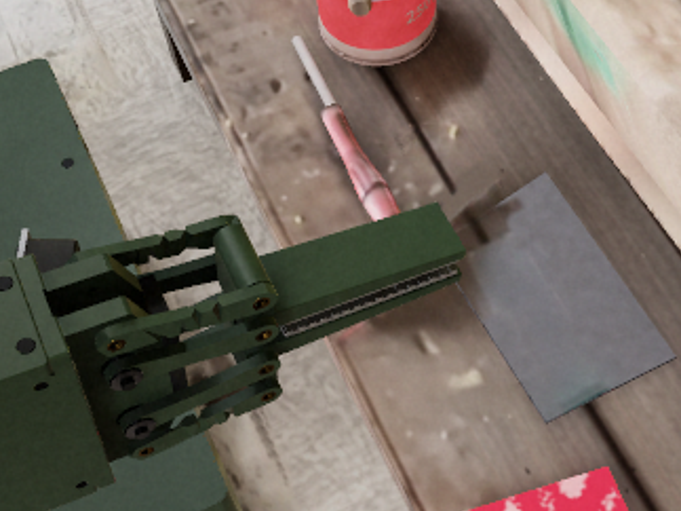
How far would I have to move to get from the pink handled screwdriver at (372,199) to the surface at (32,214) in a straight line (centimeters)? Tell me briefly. 58.1 cm or so.
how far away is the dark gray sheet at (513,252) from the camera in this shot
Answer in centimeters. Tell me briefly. Somewhere near 66.6 cm.
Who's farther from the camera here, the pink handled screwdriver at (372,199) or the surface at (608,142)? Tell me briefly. The pink handled screwdriver at (372,199) sits farther back.
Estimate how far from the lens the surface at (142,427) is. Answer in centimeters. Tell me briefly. 39.9 cm from the camera.
